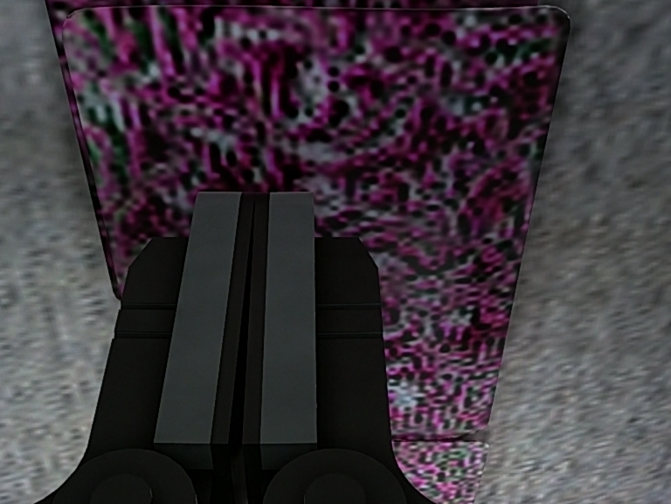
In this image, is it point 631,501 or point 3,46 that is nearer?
point 3,46

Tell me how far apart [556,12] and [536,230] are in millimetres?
41

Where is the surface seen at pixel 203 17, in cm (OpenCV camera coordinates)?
(-1.5, -2.6, 10.9)

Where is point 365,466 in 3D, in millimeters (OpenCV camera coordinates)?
(3, 18, 83)

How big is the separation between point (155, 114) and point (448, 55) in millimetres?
36

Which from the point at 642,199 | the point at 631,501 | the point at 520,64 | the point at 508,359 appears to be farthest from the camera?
the point at 631,501

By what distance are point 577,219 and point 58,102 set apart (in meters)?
0.07

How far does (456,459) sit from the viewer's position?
0.567ft

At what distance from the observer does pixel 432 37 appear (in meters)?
0.11

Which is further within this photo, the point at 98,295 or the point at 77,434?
the point at 77,434

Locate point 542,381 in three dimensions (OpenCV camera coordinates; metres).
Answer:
(0.035, 0.022, 0.166)

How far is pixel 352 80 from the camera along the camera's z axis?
0.374ft

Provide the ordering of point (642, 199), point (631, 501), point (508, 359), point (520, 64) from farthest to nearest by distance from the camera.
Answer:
point (631, 501), point (508, 359), point (642, 199), point (520, 64)

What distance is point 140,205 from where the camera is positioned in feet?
0.42

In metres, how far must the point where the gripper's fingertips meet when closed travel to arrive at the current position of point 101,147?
0.03

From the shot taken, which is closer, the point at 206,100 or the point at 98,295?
the point at 206,100

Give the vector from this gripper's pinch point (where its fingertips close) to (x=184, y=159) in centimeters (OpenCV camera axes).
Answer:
(-1.0, -1.6, 0.8)

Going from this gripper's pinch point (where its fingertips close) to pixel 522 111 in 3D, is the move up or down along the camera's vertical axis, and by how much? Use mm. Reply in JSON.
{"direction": "up", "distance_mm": 21}

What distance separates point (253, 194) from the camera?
11.1cm

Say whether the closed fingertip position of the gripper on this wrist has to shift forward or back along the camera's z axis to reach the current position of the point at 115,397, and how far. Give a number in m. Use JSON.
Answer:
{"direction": "back", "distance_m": 0.021}

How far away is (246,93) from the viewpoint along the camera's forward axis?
11.6 centimetres

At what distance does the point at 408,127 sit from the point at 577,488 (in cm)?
9.9

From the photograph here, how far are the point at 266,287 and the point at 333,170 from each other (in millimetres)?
29

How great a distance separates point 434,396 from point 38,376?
0.218 feet

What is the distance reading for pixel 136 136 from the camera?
0.12 m

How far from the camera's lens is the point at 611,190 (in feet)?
0.45

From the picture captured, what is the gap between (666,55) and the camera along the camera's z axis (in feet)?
0.40
